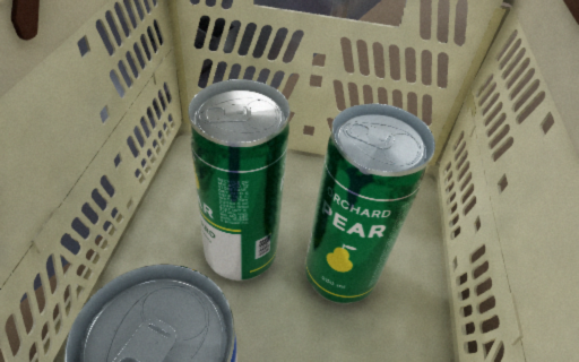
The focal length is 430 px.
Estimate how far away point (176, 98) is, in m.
0.368
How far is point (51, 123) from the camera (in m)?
0.203
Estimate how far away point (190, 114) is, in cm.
21.5
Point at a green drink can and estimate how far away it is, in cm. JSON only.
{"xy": [233, 123], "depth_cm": 21.8}
